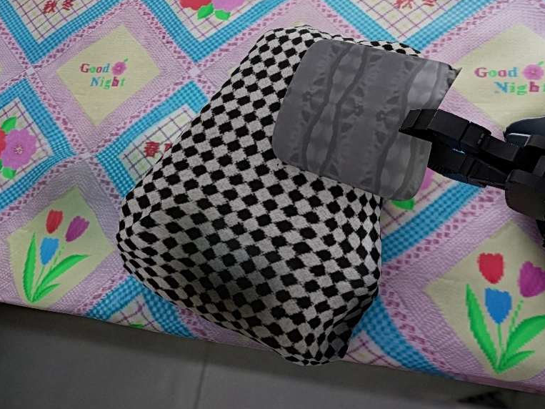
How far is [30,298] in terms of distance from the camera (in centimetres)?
81.7

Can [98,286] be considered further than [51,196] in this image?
No

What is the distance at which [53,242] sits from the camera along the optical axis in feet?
2.768

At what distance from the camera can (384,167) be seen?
0.540 m

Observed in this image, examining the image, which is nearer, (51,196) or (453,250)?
(453,250)

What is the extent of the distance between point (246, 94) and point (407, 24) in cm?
31.4

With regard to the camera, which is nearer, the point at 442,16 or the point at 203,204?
the point at 203,204

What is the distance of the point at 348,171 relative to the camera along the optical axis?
1.832 ft

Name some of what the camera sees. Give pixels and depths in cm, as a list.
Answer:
- grey folded garment [325, 139]: 56.8 cm

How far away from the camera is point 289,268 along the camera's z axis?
589 millimetres

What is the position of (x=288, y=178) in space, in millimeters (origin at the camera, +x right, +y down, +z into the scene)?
(21, -32, 605)

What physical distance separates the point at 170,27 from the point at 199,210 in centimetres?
43.9

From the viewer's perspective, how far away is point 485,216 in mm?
628

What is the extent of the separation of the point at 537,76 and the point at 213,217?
0.496 meters

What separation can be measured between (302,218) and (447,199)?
21.2 cm

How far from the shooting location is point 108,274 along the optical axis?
78.9 cm

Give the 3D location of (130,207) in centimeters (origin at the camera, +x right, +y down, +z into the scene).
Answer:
(-18.8, 0.3, 68.7)

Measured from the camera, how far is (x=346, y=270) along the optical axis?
0.552m
